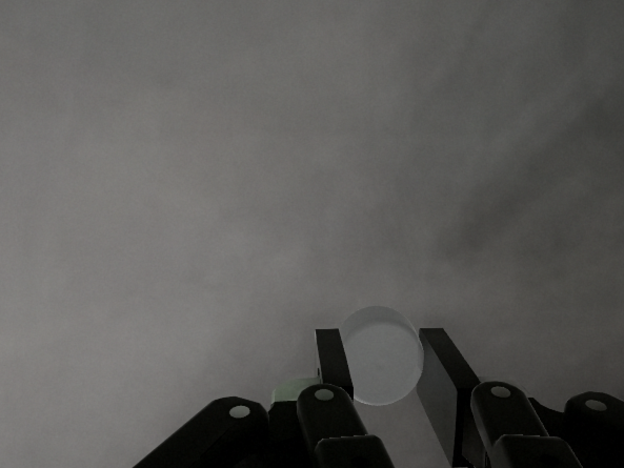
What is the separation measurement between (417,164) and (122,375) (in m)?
0.130

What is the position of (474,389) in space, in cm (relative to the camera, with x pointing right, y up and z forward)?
(3.7, -3.5, 12.7)

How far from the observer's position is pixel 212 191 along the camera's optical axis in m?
0.187

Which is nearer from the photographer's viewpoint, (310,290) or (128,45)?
(128,45)

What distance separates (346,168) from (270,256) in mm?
40

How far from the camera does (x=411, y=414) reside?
21.6 centimetres

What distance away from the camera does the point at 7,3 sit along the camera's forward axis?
16.7 centimetres

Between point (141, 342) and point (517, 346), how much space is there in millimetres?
138

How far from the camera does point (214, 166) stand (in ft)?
0.604

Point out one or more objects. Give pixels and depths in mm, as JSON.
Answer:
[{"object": "white bottle lid", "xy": [367, 333], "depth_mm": 158}]

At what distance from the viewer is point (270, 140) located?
0.183 m

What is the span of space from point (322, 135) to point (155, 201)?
0.060 meters

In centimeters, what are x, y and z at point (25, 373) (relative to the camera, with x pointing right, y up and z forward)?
(-10.3, -5.0, 20.2)

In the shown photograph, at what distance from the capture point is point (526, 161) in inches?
7.48

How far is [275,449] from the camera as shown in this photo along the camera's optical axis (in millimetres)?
111

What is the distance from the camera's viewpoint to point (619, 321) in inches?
8.25

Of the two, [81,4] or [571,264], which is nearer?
[81,4]
